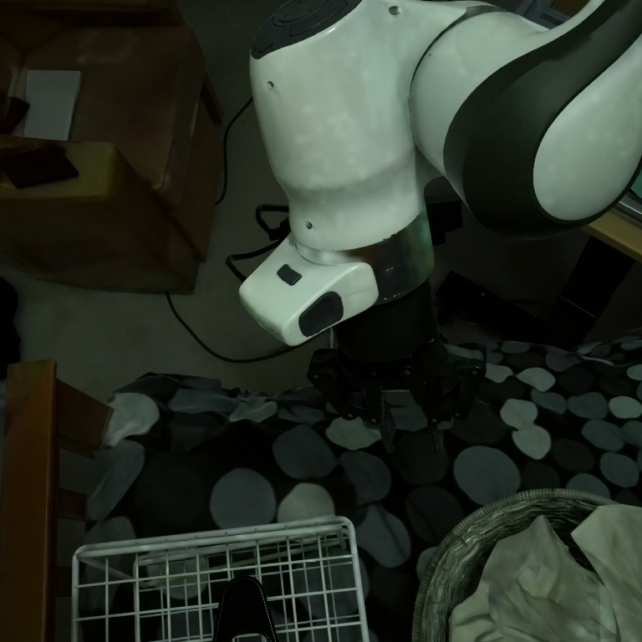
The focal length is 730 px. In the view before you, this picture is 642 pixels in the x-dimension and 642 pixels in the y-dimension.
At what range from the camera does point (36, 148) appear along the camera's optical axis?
143.3 cm

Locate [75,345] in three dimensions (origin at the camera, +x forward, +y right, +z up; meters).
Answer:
(1.970, -0.664, -0.067)

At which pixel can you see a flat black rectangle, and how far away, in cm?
[28,162], 139.8 cm

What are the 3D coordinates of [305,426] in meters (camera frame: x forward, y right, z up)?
(1.060, -0.023, -0.154)

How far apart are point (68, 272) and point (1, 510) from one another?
1.119 m

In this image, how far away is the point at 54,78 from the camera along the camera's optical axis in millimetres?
1699

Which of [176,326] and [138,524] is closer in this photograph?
[138,524]

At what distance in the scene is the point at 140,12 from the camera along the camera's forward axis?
167.6 centimetres

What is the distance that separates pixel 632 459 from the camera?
0.953 metres

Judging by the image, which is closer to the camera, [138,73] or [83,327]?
[138,73]

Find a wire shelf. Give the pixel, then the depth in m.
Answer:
(78, 556), 0.629 m

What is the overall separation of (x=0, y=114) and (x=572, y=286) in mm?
1312

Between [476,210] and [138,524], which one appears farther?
[138,524]

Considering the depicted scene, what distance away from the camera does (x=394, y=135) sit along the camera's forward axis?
0.407 m

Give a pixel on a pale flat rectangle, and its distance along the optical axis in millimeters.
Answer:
(44, 102), 1679 millimeters

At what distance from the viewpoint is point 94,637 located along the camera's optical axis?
962mm

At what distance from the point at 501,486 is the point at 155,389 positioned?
0.584 metres

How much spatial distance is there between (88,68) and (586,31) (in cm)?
160.1

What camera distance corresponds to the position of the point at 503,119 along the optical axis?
336 mm

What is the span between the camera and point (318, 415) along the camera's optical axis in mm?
1100
